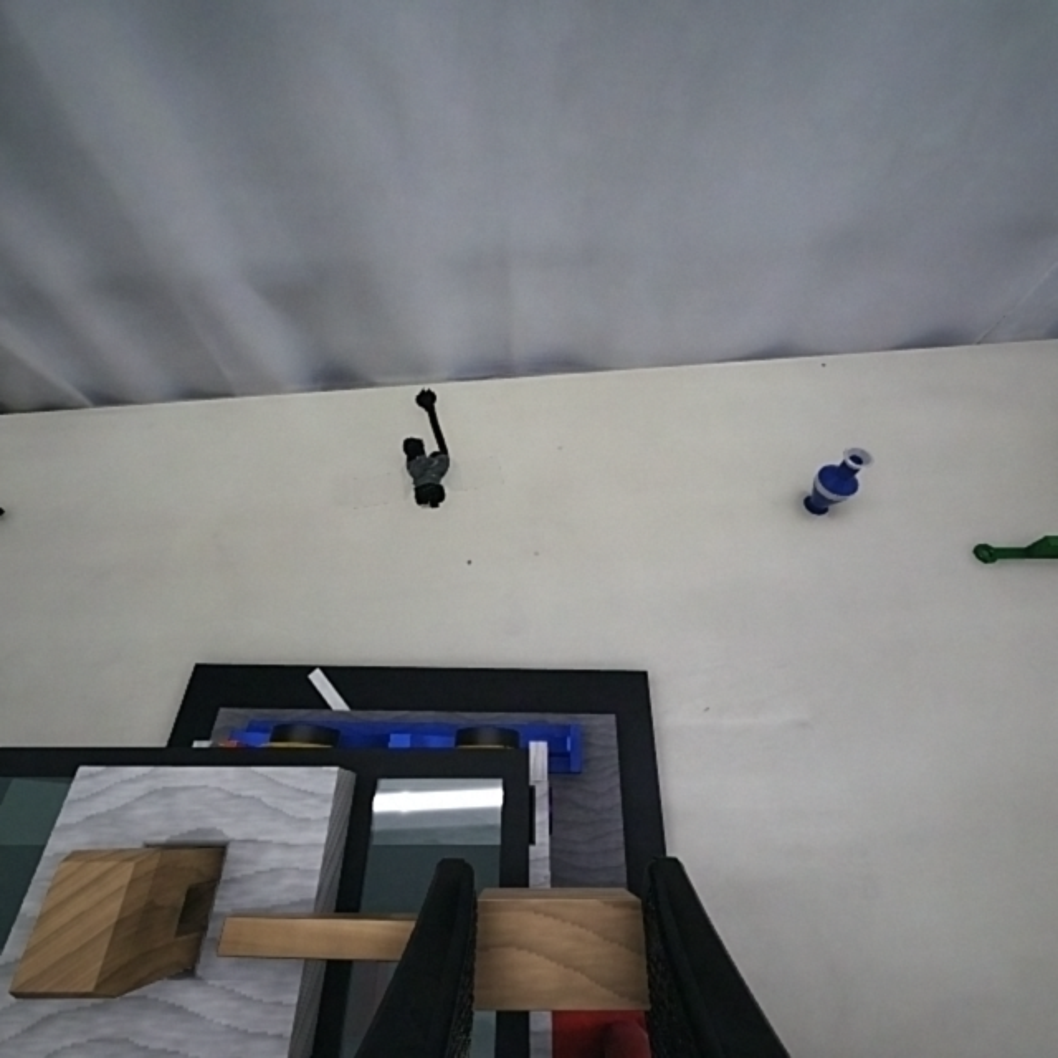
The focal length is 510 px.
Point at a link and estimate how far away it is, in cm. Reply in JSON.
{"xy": [1042, 551], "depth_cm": 37.9}
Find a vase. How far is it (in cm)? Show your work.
Pixel: (825, 495)
Opposite edges: (807, 510), (867, 450)
Span in the image = √((867 − 807)² + (510 − 450)²) = 85 px
Physical span ≈ 6.5 cm
Depth = focal length × physical span ÷ span in the image = 510 × 6.5 ÷ 85 = 39.0 cm
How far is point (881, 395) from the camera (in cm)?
47.8
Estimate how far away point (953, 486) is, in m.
0.42
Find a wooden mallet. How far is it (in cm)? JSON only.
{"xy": [531, 969], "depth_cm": 8.1}
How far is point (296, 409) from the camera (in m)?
0.46
